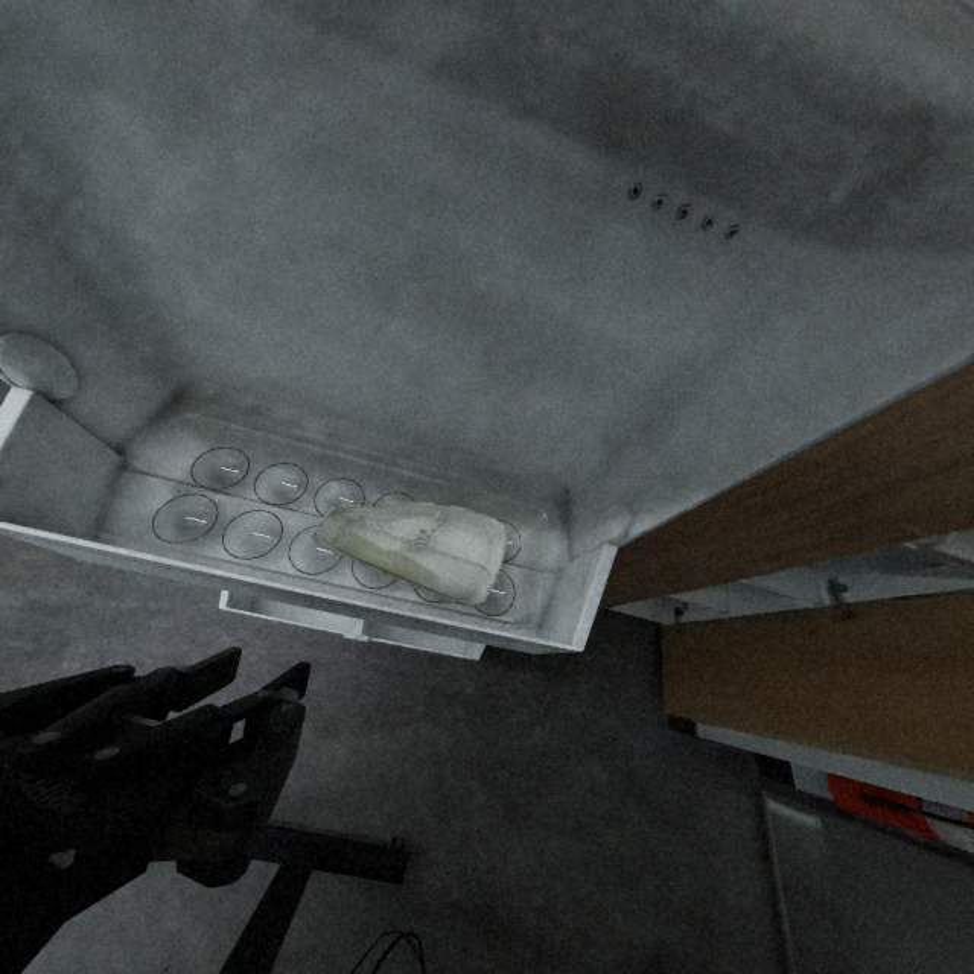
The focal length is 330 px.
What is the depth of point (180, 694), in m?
0.178
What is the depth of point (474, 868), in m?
1.090
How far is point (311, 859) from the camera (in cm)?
88.9
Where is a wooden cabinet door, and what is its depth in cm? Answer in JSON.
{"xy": [863, 667], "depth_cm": 85.7}
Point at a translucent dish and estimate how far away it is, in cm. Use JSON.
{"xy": [442, 562], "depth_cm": 29.1}
